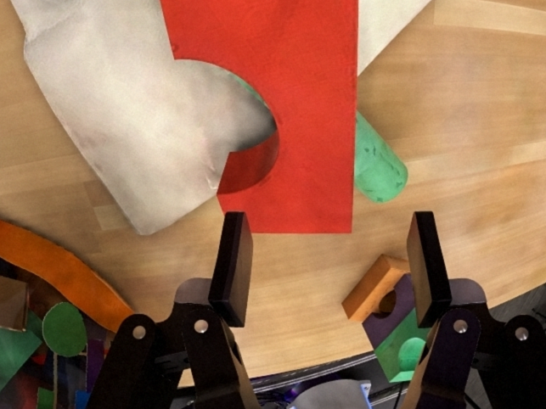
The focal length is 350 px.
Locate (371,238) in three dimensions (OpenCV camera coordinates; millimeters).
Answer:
(87, 32, 306)

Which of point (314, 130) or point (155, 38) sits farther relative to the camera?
point (155, 38)

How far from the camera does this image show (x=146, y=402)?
8.7cm

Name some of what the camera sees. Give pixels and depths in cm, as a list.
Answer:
- light orange block (379, 272): 31.4 cm
- purple block (379, 325): 31.6 cm
- red arch block (218, 18): 11.5 cm

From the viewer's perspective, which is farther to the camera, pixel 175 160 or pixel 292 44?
pixel 175 160

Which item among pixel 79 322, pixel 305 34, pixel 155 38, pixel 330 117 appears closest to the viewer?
pixel 305 34

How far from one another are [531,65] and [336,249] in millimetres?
241

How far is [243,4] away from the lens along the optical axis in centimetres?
11.0

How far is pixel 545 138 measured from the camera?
27.6cm

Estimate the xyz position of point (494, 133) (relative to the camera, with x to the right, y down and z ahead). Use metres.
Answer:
(0.195, -0.060, 0.262)

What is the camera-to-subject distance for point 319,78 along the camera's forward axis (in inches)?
5.09

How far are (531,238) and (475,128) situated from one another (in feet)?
0.749

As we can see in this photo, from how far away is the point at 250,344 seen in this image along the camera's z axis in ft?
1.210

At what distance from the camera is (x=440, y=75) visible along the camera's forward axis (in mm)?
224

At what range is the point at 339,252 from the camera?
0.308 metres

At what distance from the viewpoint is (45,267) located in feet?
0.772

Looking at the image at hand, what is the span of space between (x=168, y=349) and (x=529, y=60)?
1.060 ft

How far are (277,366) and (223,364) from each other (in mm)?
357
